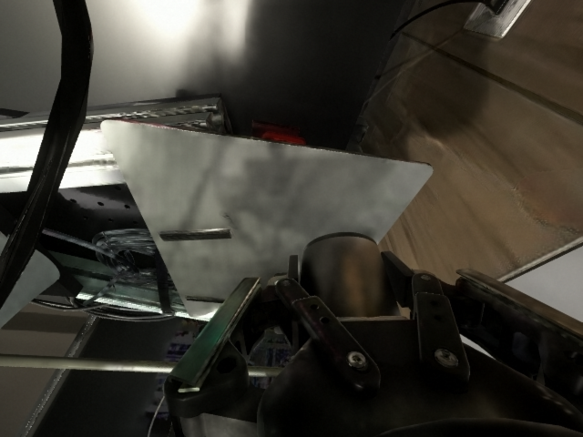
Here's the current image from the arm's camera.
Tell me the distance from the camera to the dark grey cable coil at <133, 235>.

0.250 meters.

Depth to the spot at <34, 338>, please.

0.930 meters.

How far into the scene is the spot at <351, 131>, counting from the camera?

0.183 meters.

Going by depth from the camera, is the spot at <145, 308> the nearer one relative to the spot at <34, 30>?

No.

What's the camera depth reading for the spot at <188, 395>?

0.060 meters.

Give me the range from the camera to the spot at <207, 90>.

0.160 meters.

Tell me the distance between the spot at <34, 30> and the spot at <34, 338>.

1.376 meters.

Looking at this photo, what's the depth of the spot at <322, 127>?

0.180 meters.

